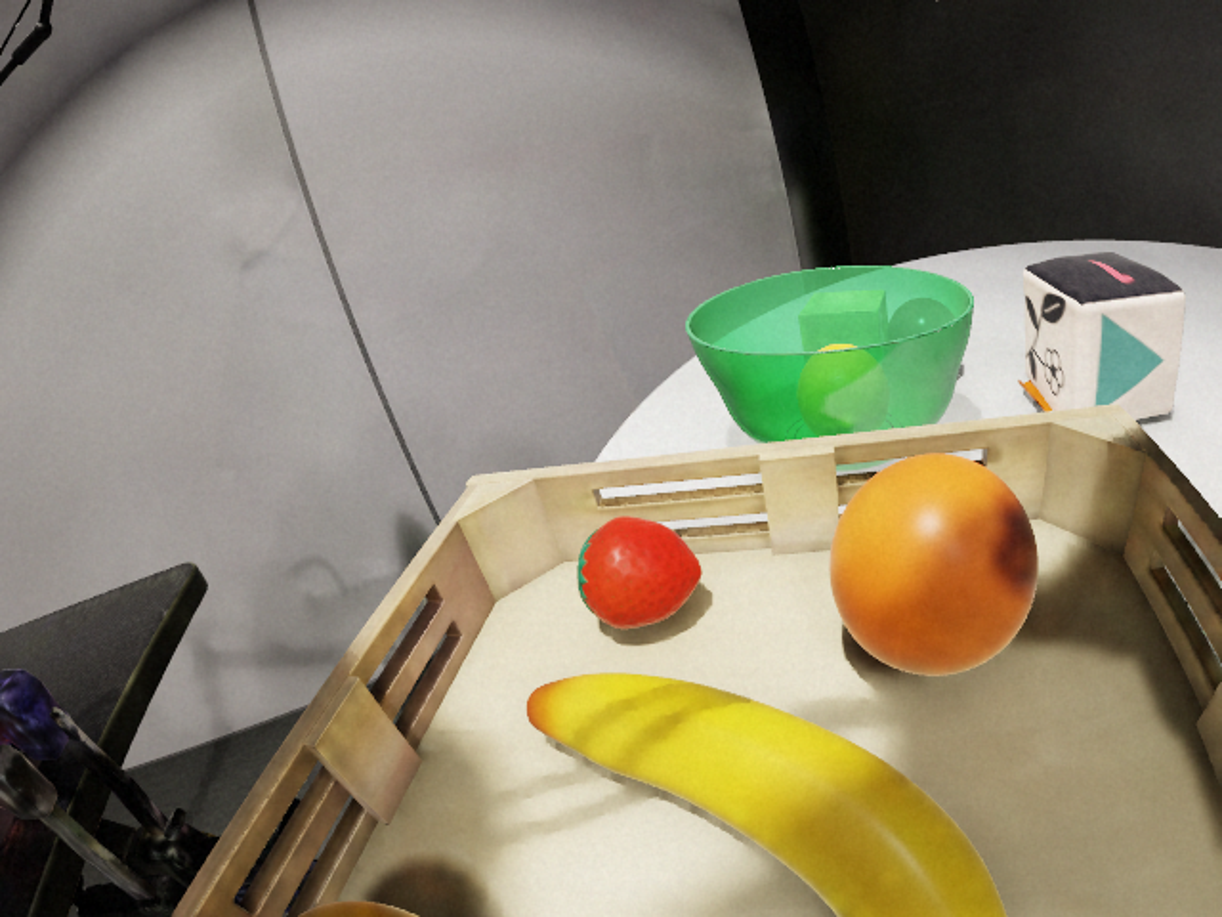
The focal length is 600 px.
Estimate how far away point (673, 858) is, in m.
0.147
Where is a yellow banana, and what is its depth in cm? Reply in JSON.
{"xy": [907, 849], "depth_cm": 10.0}
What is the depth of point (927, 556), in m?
0.144
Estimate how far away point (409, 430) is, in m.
1.147
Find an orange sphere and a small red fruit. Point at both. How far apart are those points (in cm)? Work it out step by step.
Orange sphere: at (963, 549), depth ≈ 14.1 cm
Small red fruit: at (629, 591), depth ≈ 21.5 cm
Difference across the image ≈ 9.0 cm
Depth difference = 21.5 − 14.1 = 7.4 cm
Total distance = √(difference across the image² + depth difference²) = √(9.0² + 7.4²) = 11.7 cm
